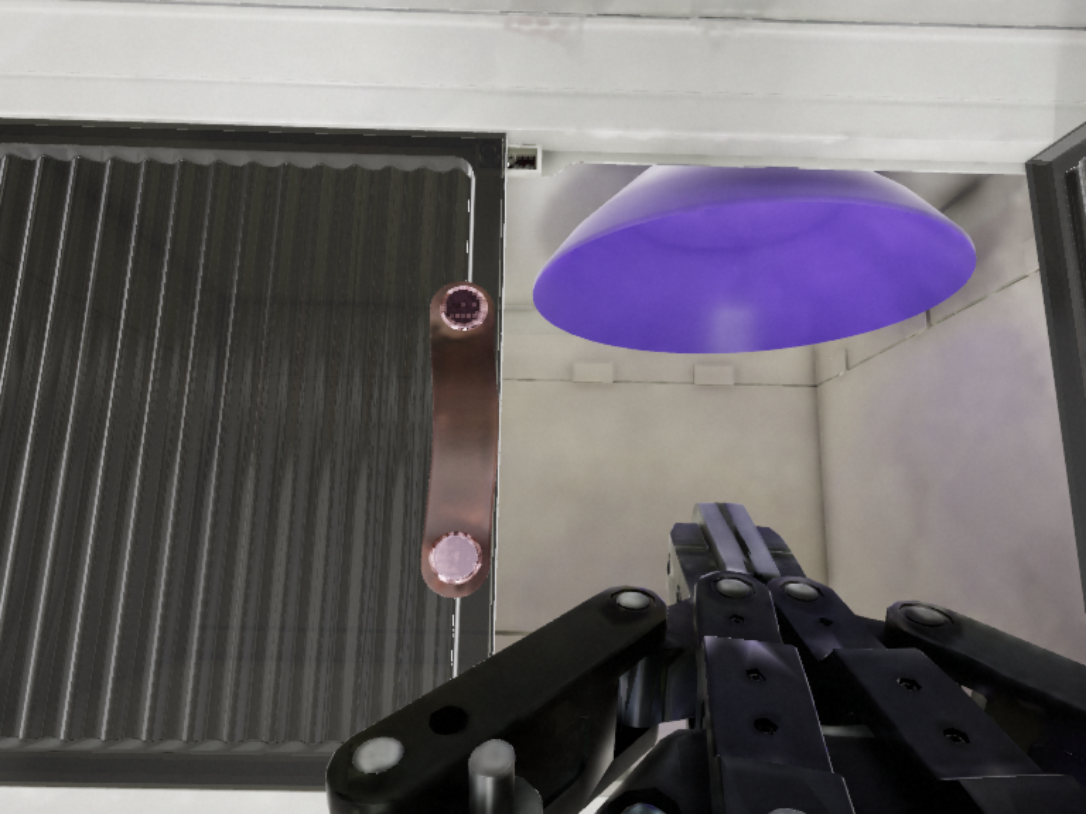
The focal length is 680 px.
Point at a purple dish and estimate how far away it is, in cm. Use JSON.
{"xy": [614, 281], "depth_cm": 39.1}
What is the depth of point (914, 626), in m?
0.10
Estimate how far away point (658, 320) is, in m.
0.42
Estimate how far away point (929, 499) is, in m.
0.36
